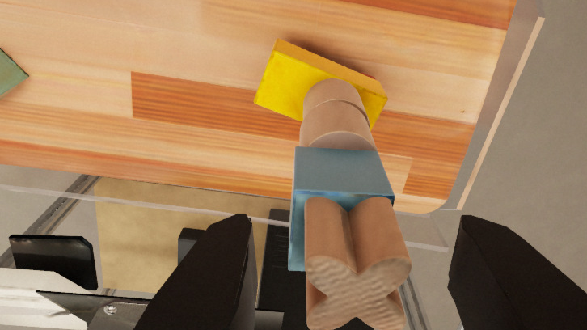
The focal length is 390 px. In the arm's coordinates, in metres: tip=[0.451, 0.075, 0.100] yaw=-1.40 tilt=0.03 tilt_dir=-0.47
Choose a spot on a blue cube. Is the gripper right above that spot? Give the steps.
Blue cube: at (355, 178)
Going straight down, the gripper lands at: (351, 225)
Offset right in the image ≈ 0.002 m
Offset up in the image ≈ 0.012 m
Image right, in the arm's axes = (cos(yaw), sin(yaw)) = (cos(-1.40), sin(-1.40)) = (0.170, -0.985)
Image up, in the arm's axes = (-sin(yaw), cos(yaw)) = (0.985, 0.170)
Move = offset right * image right + offset up * image up = 0.002 * (0.170, -0.985) + 0.012 * (0.985, 0.170) = (0.012, 0.000) m
Goal = tip + move = (0.451, 0.075) + (0.012, 0.000) = (0.463, 0.075) m
Distance to move = sqrt(0.012^2 + 0.000^2) = 0.012 m
Lined up (within 0.02 m)? 0.012 < 0.02, so yes
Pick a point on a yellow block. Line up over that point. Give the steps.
Yellow block: at (285, 85)
Going straight down, the gripper lands at: (351, 225)
Offset right in the image ≈ -0.023 m
Offset up in the image ≈ 0.015 m
Image right, in the arm's axes = (cos(yaw), sin(yaw)) = (cos(-1.40), sin(-1.40)) = (0.170, -0.985)
Image up, in the arm's axes = (-sin(yaw), cos(yaw)) = (0.985, 0.170)
Move = offset right * image right + offset up * image up = -0.023 * (0.170, -0.985) + 0.015 * (0.985, 0.170) = (0.011, 0.025) m
Goal = tip + move = (0.451, 0.075) + (0.011, 0.025) = (0.462, 0.100) m
Distance to move = sqrt(0.011^2 + 0.025^2) = 0.027 m
Already lined up (within 0.02 m)? 0.027 >= 0.02, so no
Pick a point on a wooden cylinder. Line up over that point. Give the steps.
Wooden cylinder: at (345, 132)
Going straight down, the gripper lands at: (351, 225)
Offset right in the image ≈ 0.000 m
Offset up in the image ≈ 0.017 m
Image right, in the arm's axes = (cos(yaw), sin(yaw)) = (cos(-1.40), sin(-1.40)) = (0.170, -0.985)
Image up, in the arm's axes = (-sin(yaw), cos(yaw)) = (0.985, 0.170)
Move = offset right * image right + offset up * image up = 0.000 * (0.170, -0.985) + 0.017 * (0.985, 0.170) = (0.017, 0.003) m
Goal = tip + move = (0.451, 0.075) + (0.017, 0.003) = (0.468, 0.078) m
Distance to move = sqrt(0.017^2 + 0.003^2) = 0.017 m
Already lined up (within 0.02 m)? 0.017 < 0.02, so yes
